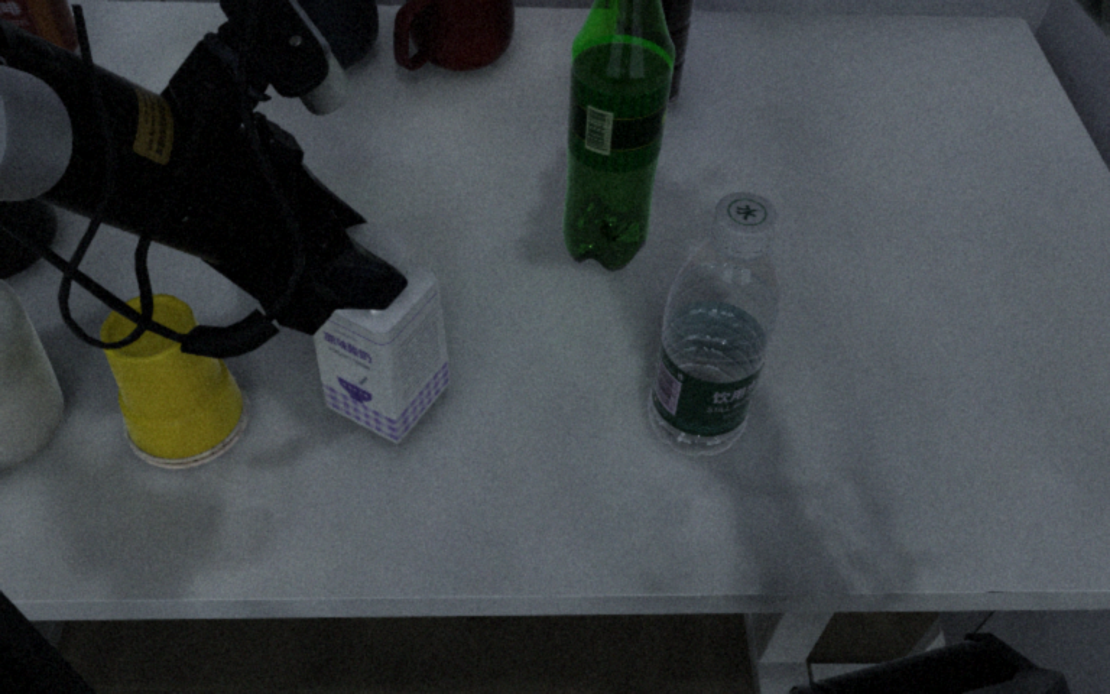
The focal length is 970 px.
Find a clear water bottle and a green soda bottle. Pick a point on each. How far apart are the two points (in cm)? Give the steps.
Clear water bottle: at (687, 392), depth ~ 54.3 cm
Green soda bottle: at (617, 52), depth ~ 54.9 cm
Difference in the image plane ~ 19.5 cm
Depth difference = 54.9 - 54.3 = 0.6 cm
Total distance = sqrt(difference in the image plane**2 + depth difference**2) = sqrt(19.5**2 + 0.6**2) = 19.5 cm
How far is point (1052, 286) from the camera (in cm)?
69.4
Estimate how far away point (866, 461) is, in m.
0.595
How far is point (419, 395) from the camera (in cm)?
57.2
